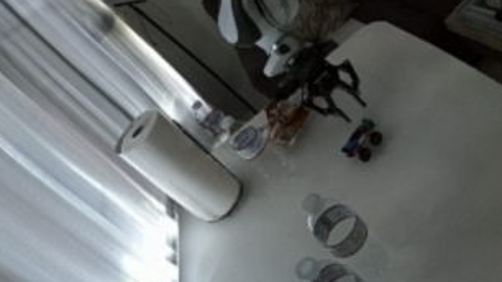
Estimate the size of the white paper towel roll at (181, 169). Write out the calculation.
Actual span ≈ 30.4 cm
Opposite edges: (129, 125), (229, 209)
Span in pixels = √((229 - 129)² + (209 - 125)²) = 131 px
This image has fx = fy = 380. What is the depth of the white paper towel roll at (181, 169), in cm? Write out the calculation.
Distance = focal length × actual span / span in pixels = 380 × 30.4 / 131 = 88.2 cm
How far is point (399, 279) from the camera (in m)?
0.485
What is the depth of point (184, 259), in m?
0.890
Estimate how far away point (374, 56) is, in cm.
90.8
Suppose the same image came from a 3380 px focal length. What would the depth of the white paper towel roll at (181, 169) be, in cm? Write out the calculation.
Distance = focal length × actual span / span in pixels = 3380 × 30.4 / 131 = 784.4 cm
